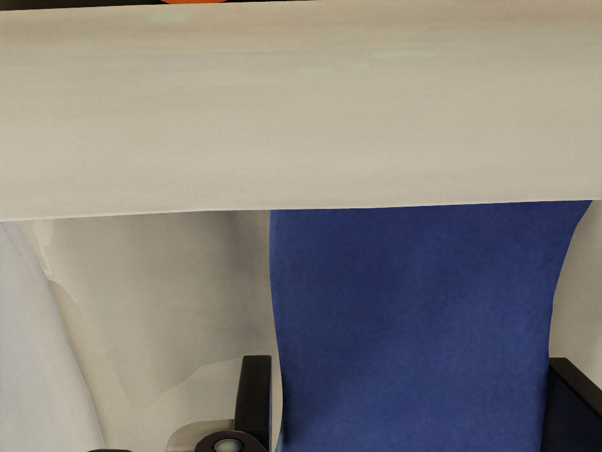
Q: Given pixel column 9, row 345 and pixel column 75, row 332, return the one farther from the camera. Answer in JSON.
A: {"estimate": "pixel column 75, row 332"}
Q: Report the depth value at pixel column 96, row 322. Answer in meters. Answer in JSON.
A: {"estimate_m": 0.180}
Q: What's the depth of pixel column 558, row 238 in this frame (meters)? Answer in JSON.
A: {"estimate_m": 0.145}
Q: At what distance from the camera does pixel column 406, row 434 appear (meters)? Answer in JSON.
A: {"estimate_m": 0.154}
